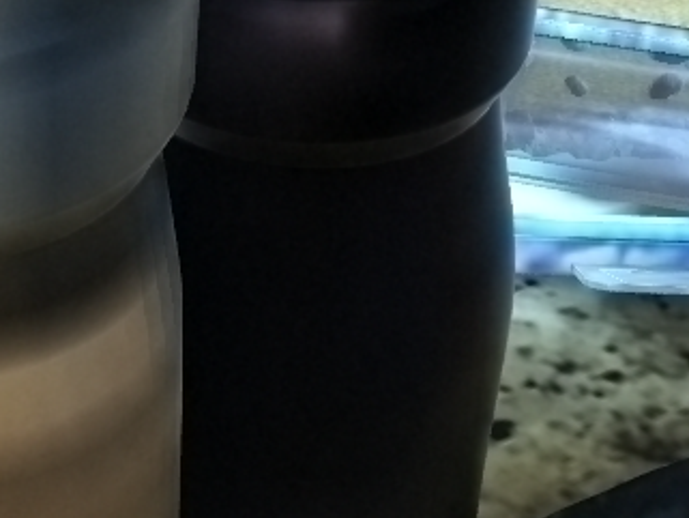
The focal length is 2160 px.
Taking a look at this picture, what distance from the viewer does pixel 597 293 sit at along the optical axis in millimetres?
547

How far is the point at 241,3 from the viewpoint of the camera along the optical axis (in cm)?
30.7

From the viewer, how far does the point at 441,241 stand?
34.3 cm

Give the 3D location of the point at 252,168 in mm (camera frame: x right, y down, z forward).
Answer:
(-14, -14, 329)

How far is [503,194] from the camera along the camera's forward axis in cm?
35.8

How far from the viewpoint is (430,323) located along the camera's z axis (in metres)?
0.348

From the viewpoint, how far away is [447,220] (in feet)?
1.124

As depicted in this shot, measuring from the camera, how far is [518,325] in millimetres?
535

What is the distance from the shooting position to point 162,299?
0.979ft

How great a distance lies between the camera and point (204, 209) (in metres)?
0.335
